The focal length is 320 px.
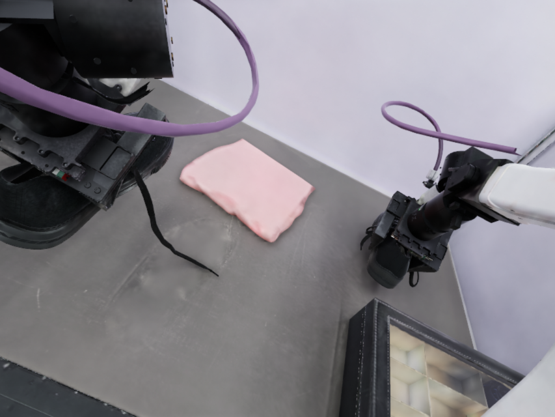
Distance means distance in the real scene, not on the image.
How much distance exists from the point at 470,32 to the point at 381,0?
203 mm

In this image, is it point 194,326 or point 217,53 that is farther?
point 217,53

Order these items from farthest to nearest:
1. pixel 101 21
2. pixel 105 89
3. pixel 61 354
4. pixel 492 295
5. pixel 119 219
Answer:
pixel 492 295 > pixel 119 219 > pixel 61 354 > pixel 105 89 > pixel 101 21

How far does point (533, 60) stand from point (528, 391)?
2.454ft

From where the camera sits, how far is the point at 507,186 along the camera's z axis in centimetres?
35.1

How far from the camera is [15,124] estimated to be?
0.241m

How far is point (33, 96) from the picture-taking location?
0.377ft

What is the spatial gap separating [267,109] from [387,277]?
0.568m

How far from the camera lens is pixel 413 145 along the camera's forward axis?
861 millimetres

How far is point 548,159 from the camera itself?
2.432 ft

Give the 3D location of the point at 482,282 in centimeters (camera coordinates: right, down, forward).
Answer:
(49.0, 17.6, 75.7)

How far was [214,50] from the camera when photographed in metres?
0.832

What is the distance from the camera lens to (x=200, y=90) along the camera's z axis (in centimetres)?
90.7

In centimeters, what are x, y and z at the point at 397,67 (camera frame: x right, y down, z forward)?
(28.7, -33.7, 75.7)

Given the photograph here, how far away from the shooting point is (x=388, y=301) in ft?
2.065

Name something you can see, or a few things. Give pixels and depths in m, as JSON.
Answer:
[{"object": "pink folded cloth", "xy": [278, 198], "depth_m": 0.693}, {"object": "lace", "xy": [139, 184], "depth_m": 0.370}]

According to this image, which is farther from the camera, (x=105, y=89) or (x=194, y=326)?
(x=194, y=326)

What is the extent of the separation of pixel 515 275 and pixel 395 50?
567mm
